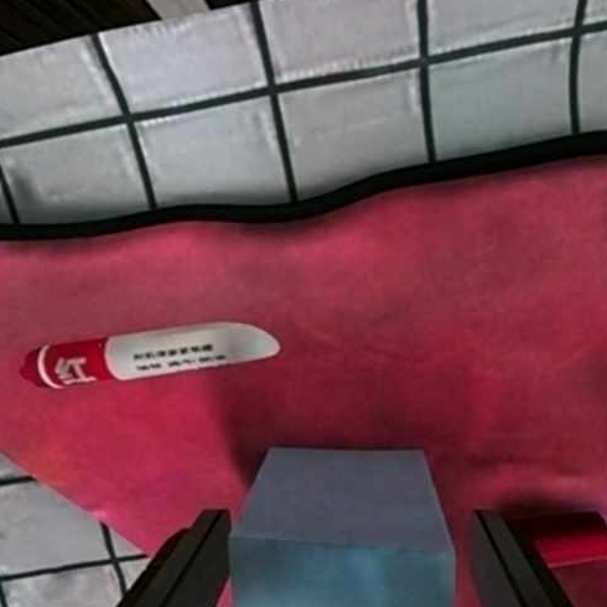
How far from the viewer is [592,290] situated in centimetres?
10.7

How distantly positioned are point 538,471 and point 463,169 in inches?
4.10

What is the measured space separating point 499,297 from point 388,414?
5.0 centimetres

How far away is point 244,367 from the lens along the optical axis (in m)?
0.12

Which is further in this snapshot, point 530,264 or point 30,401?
point 30,401

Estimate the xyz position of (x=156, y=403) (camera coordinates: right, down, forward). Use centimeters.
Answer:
(-4.5, 3.3, 12.9)

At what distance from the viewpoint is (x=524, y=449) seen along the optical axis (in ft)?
0.38

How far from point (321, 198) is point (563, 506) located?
131 mm

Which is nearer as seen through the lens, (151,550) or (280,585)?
(280,585)

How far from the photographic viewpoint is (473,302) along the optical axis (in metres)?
0.10

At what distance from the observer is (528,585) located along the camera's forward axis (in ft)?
0.23

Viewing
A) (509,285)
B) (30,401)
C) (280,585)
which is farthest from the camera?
(30,401)

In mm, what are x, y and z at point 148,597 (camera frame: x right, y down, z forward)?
(-32, 62, 82)

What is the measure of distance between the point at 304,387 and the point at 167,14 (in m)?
0.50

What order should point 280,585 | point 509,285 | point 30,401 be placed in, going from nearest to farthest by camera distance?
point 280,585
point 509,285
point 30,401

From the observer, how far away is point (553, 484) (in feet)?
0.38

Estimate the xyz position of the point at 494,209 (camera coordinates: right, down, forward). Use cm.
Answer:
(5.9, -2.8, 11.0)

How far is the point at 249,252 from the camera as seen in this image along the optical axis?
119 millimetres

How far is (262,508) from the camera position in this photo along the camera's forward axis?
95 mm

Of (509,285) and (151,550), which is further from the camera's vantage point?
(151,550)

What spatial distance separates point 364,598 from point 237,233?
103 millimetres

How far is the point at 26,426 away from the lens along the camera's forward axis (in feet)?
0.47

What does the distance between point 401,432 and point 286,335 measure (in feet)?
0.16
